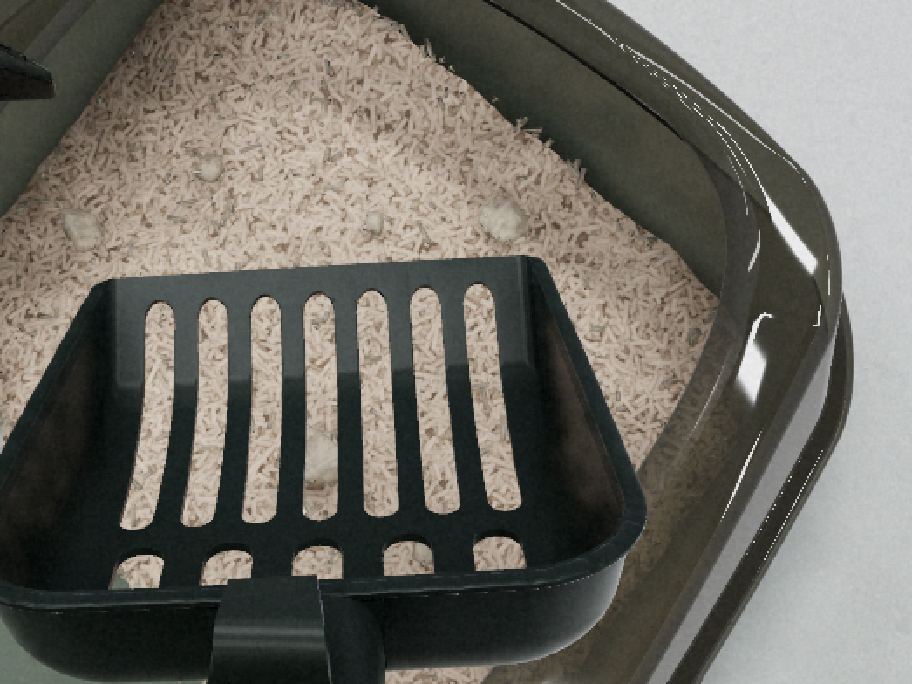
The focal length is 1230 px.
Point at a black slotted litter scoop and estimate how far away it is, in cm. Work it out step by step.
Pixel: (39, 517)
Edge pixels: (108, 683), (606, 403)
Apparent size = √((606 − 108)² + (683 − 403)²) = 571 px
Physical size ≈ 9.2 cm
Distance = focal length × physical size ÷ apparent size = 1230 × 9.2 ÷ 571 = 19.8 cm
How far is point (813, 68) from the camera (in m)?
0.434
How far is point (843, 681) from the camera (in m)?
0.370
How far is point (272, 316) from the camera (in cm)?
38.2
